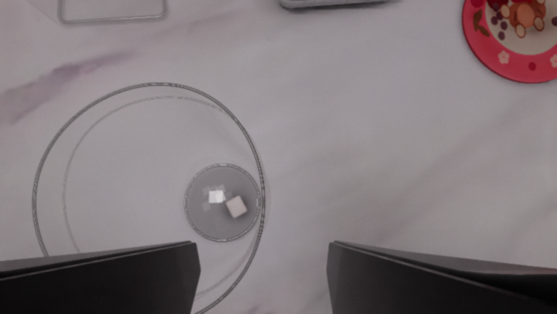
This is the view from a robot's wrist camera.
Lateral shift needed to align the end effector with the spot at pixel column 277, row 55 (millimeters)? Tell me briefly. 3 millimetres to the right, roughly.
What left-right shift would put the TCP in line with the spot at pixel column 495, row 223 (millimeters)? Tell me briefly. 180 millimetres to the right or so.
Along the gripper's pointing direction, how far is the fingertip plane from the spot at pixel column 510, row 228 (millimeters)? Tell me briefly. 134 millimetres along the approach axis.
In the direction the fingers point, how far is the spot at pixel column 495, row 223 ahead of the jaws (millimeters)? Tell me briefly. Something like 137 millimetres.
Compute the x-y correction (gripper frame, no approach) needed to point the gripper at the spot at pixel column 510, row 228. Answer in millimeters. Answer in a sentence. Move 192 millimetres to the right and 114 millimetres down.
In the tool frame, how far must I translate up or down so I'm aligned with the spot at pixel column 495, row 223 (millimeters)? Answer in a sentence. It's 111 millimetres down in the gripper's frame.
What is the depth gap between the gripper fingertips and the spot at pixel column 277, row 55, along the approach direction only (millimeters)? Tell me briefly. Something like 232 millimetres.
